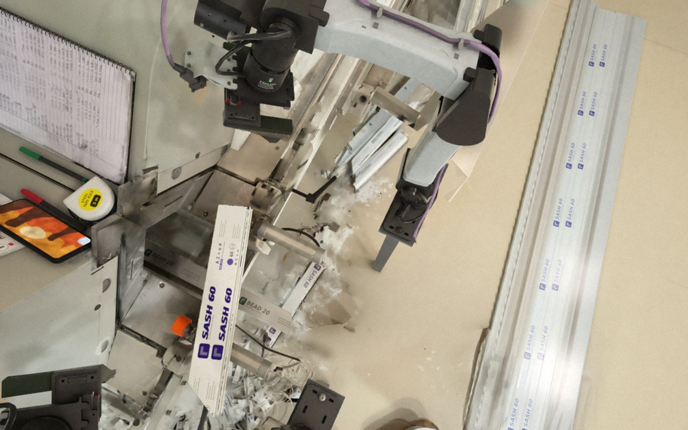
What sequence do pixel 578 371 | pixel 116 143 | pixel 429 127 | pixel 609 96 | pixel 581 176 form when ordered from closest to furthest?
pixel 429 127, pixel 116 143, pixel 578 371, pixel 581 176, pixel 609 96

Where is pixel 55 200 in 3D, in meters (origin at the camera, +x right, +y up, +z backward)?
(-0.506, 0.026, -0.725)

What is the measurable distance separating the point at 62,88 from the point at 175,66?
0.962ft

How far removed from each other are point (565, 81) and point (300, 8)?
201.7cm

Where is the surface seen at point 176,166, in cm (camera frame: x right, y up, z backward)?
(-32.2, 9.3, -79.4)

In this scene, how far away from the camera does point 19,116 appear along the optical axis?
0.74 metres

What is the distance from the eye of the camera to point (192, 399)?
5.224 feet

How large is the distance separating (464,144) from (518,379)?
1.41 m

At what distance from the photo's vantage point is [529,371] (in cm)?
164.6

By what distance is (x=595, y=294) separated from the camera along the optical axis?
1.76 meters

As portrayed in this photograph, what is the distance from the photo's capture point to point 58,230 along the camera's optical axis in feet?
2.25

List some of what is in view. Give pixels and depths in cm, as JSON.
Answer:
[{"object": "white window profile", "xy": [206, 381], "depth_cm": 74.0}, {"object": "smartphone", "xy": [49, 229], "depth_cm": 68.1}, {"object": "spiral notebook", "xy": [37, 97], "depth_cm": 70.7}]

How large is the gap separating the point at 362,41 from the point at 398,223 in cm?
48.5

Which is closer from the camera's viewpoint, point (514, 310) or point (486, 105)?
point (486, 105)

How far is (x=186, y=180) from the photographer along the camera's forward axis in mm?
865

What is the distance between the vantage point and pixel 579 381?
165.6 cm

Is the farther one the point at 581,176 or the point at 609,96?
the point at 609,96

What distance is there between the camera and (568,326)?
1.72m
